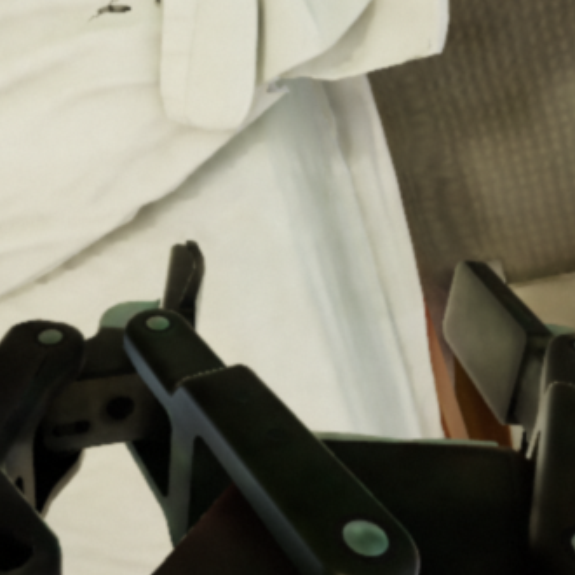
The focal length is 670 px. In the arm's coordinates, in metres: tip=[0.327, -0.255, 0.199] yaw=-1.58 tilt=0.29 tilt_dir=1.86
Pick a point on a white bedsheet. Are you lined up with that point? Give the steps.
White bedsheet: pixel (110, 131)
Going straight down, the gripper lands at: (379, 64)
Offset right in the image: about -0.146 m
Offset up in the image: about -0.046 m
Image right, in the arm's axes = (cos(yaw), sin(yaw)) = (cos(-1.58), sin(-1.58)) = (-0.009, -1.000)
Image up, in the arm's axes = (-sin(yaw), cos(yaw)) = (1.000, -0.009)
Move = offset right * image right + offset up * image up = -0.146 * (-0.009, -1.000) + (-0.046) * (1.000, -0.009) = (-0.045, 0.146) m
New position = tip + move = (0.327, -0.255) + (-0.045, 0.146) = (0.282, -0.109) m
Distance to move = sqrt((-0.045)^2 + 0.146^2) = 0.153 m
Lined up (within 0.02 m)? 0.153 >= 0.02, so no
